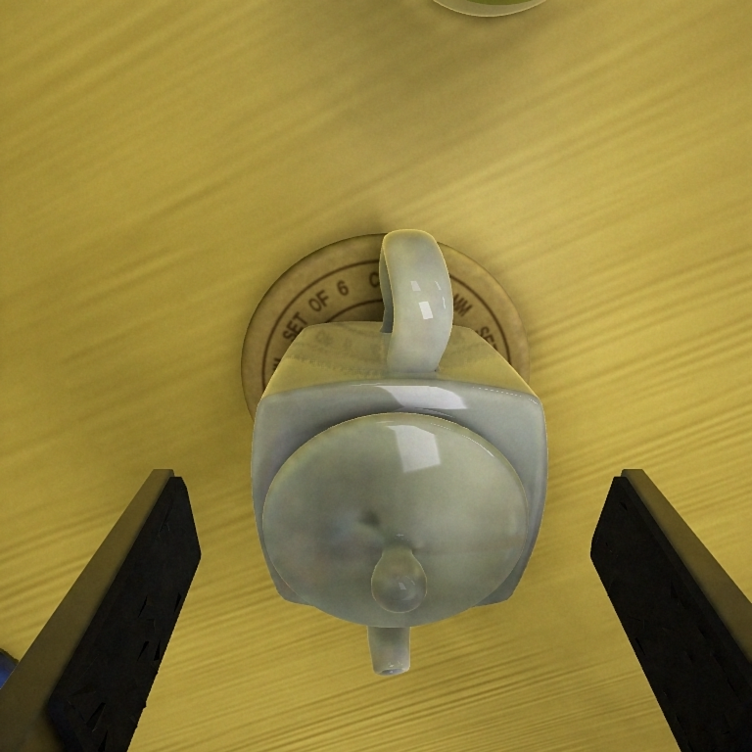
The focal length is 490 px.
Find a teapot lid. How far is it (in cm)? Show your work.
Position in the image: (359, 483)
Edges: (262, 519), (528, 519)
Apparent size = 528 - 262 = 266 px
True size ≈ 5.4 cm
Distance from the camera = focal length * true size / apparent size = 490 * 5.4 / 266 = 9.9 cm
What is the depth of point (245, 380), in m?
0.166
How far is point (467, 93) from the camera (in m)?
0.137
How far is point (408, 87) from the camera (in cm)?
13.6
